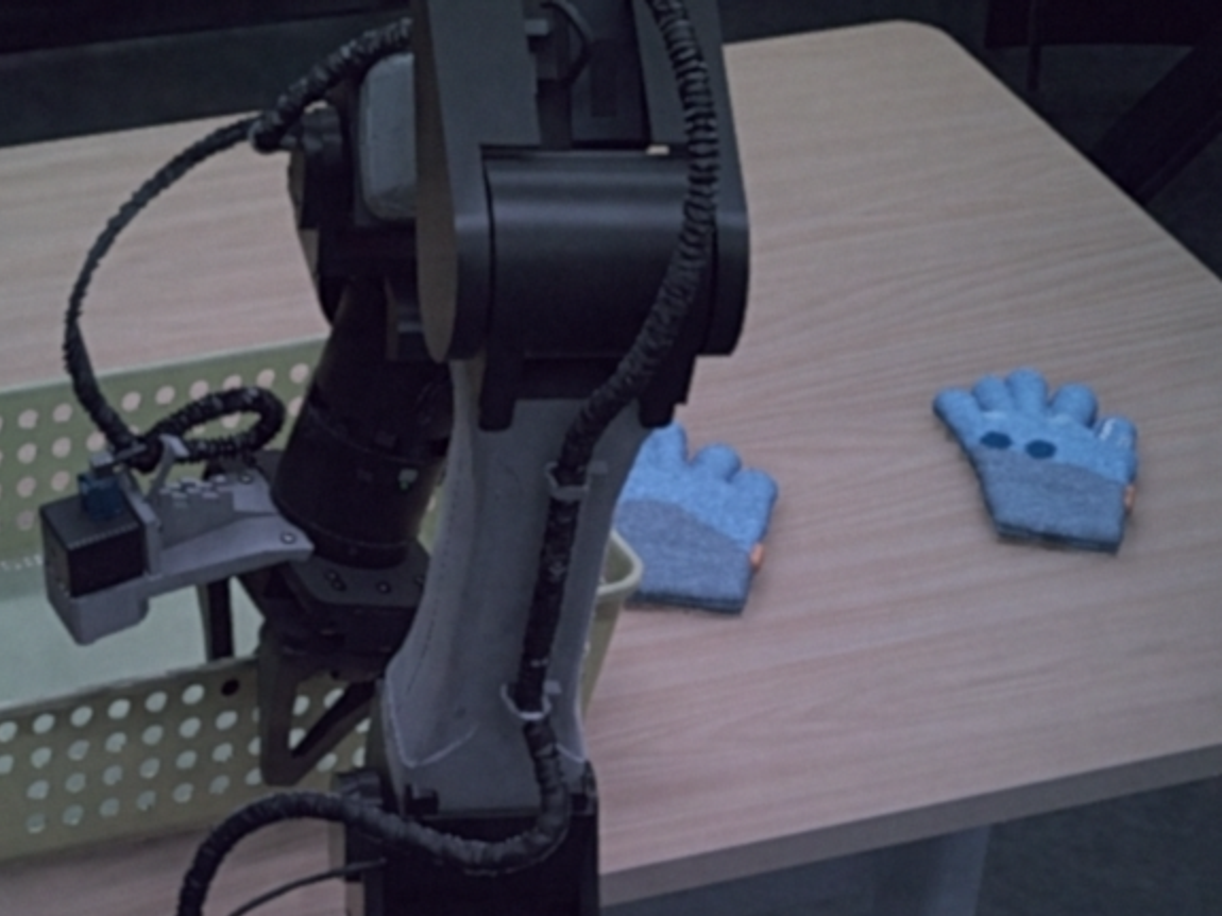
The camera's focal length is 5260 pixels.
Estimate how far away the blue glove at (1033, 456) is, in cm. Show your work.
Actual span ≈ 7.7 cm
Endpoints: (958, 442), (1135, 475)
Apparent span = √((1135 − 958)² + (475 − 442)²) = 180 px
Distance = focal length × actual span / apparent span = 5260 × 7.7 / 180 = 225.0 cm
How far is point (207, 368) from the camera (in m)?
2.124
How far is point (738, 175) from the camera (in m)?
1.584
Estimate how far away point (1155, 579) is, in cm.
219.6
